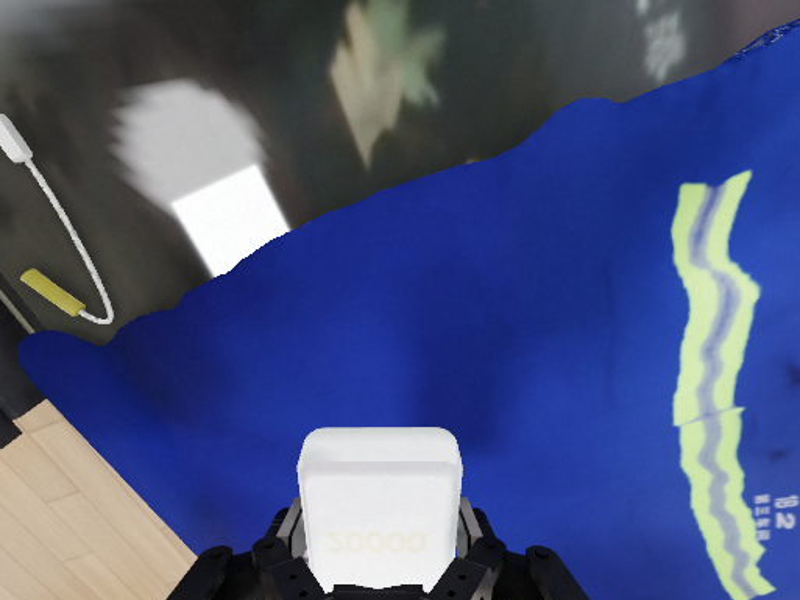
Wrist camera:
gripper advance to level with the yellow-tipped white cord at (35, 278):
103 mm
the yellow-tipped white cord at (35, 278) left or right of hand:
left
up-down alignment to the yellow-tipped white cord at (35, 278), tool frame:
129 mm up
